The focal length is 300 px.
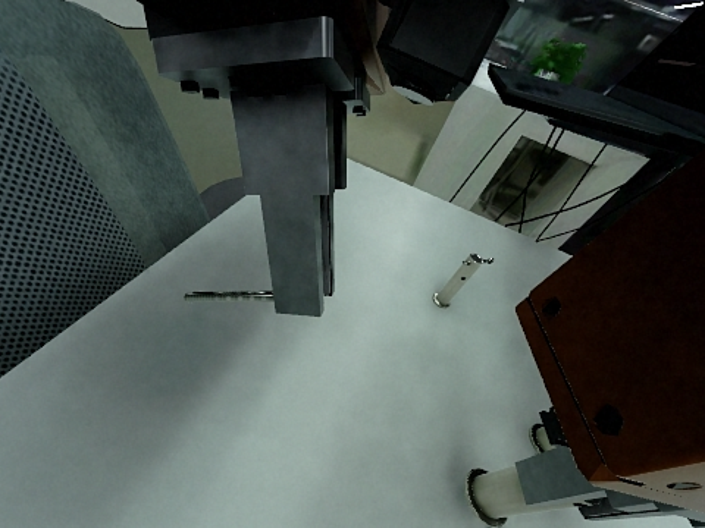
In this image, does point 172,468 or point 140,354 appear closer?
point 172,468

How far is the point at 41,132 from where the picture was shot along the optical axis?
18.8cm

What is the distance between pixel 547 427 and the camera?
0.071 metres

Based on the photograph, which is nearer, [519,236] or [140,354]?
[140,354]

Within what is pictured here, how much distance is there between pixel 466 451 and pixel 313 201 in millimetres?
215

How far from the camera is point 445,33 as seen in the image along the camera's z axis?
69 millimetres

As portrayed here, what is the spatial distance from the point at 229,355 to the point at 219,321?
29 mm

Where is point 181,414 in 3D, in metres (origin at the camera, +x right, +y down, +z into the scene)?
(-0.102, 0.089, 0.170)

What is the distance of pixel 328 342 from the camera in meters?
0.237

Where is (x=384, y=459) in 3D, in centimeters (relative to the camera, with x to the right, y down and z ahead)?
(1.8, 12.4, 19.1)

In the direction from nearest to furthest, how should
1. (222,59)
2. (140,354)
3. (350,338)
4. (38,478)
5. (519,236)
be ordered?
(222,59) < (38,478) < (140,354) < (350,338) < (519,236)

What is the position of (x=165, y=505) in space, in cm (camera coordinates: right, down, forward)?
(-9.4, 11.9, 14.2)

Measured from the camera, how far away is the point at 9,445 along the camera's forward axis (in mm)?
136

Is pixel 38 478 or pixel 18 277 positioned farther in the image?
pixel 18 277

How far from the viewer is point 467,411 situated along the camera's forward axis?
0.771ft

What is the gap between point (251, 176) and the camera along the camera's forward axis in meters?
0.083

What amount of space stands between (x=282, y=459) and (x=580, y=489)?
0.461 ft

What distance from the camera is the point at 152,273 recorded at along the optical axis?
0.227 m

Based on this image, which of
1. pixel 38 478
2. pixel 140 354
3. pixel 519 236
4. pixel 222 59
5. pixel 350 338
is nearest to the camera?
pixel 222 59

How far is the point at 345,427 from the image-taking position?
0.196m

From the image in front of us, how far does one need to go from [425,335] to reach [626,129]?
1.233ft

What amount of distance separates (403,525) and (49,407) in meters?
0.206

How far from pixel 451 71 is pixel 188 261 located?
0.802 feet
